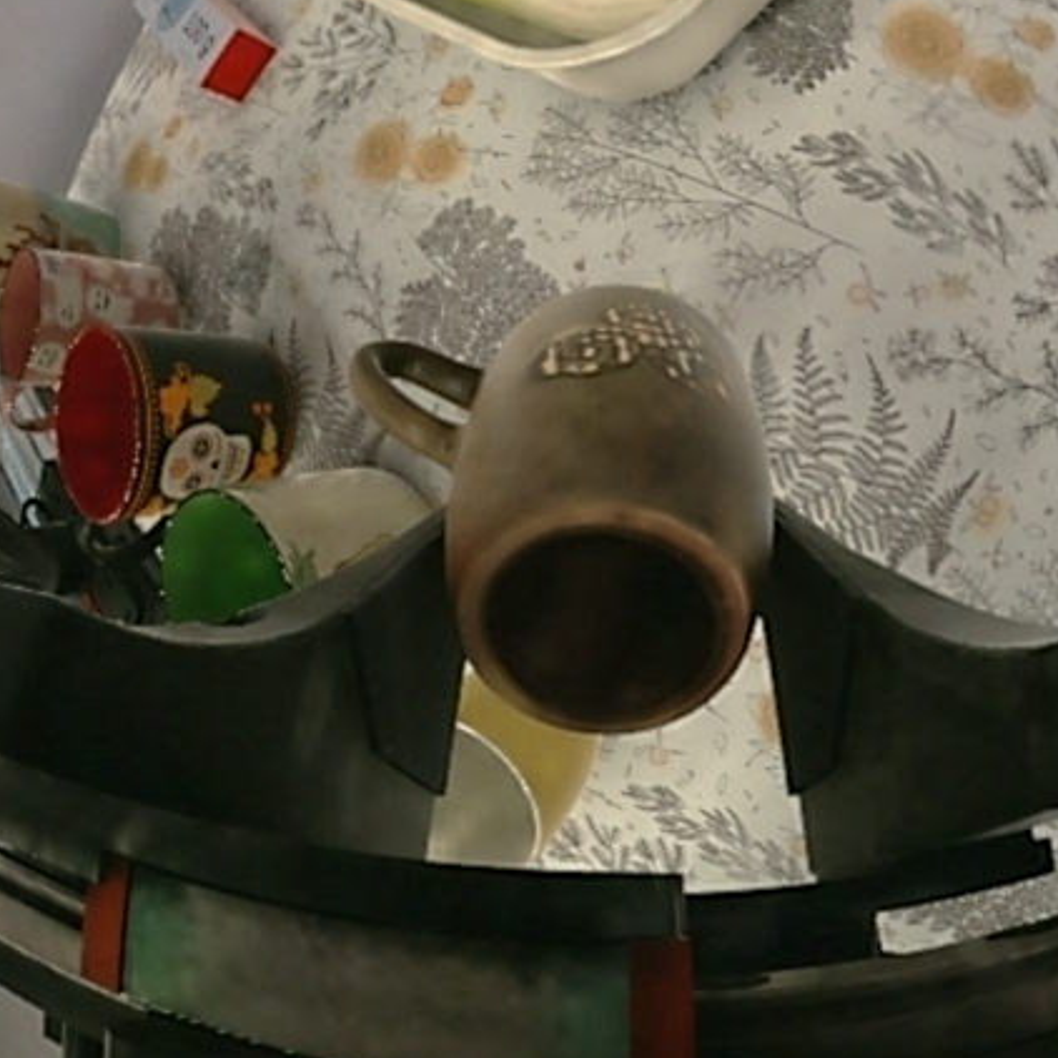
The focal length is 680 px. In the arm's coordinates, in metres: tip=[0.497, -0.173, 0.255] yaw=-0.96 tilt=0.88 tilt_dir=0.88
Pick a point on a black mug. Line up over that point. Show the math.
Black mug: at (126, 399)
Where the gripper would land: (732, 445)
Gap right in the image ≈ -0.349 m
Gap up in the image ≈ 0.026 m
Image right, in the arm's axes = (cos(yaw), sin(yaw)) = (cos(-0.96), sin(-0.96)) = (0.574, -0.819)
Image up, in the arm's axes = (-sin(yaw), cos(yaw)) = (0.819, 0.574)
Move = gap right × image right + gap up × image up = -0.349 × (0.574, -0.819) + 0.026 × (0.819, 0.574) = (-0.179, 0.301) m
New position = tip + move = (0.497, -0.173) + (-0.179, 0.301) = (0.318, 0.128) m
Length of the move = √((-0.179)² + 0.301²) = 0.350 m
Lined up already (within 0.02 m)? 0.350 ≥ 0.02, so no
